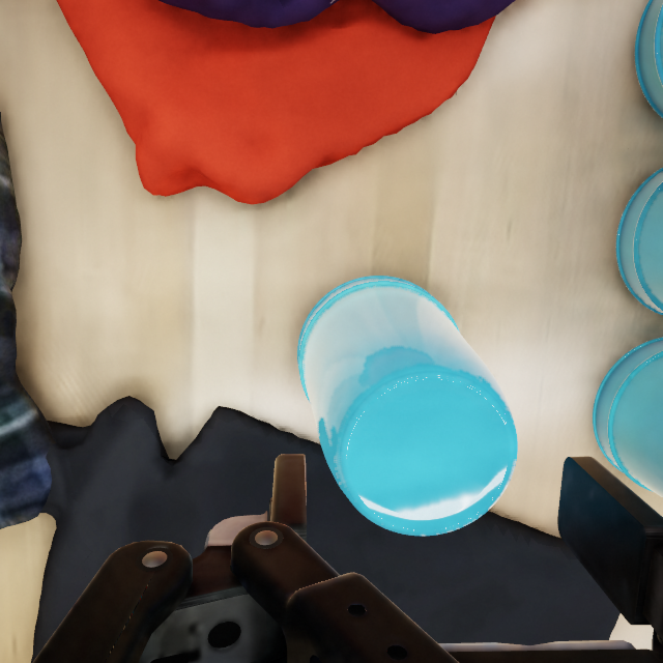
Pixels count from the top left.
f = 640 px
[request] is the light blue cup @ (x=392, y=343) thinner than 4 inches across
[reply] Yes
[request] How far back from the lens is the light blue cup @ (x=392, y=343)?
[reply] 19.1 centimeters
